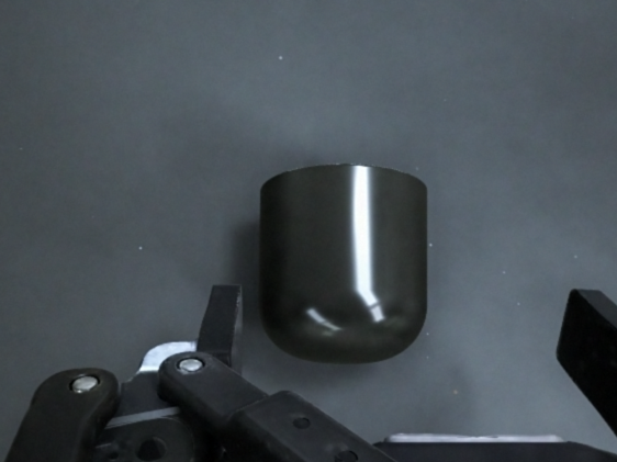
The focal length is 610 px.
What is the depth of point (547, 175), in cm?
22.6
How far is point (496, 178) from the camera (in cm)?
22.5
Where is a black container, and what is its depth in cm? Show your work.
Location: (324, 308)
Opposite edges: (342, 163), (342, 364)
Span in pixels = 364 − 163 = 201 px
Physical span ≈ 5.6 cm
Distance = focal length × physical span ÷ span in pixels = 610 × 5.6 ÷ 201 = 17.0 cm
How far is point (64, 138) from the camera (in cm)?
21.4
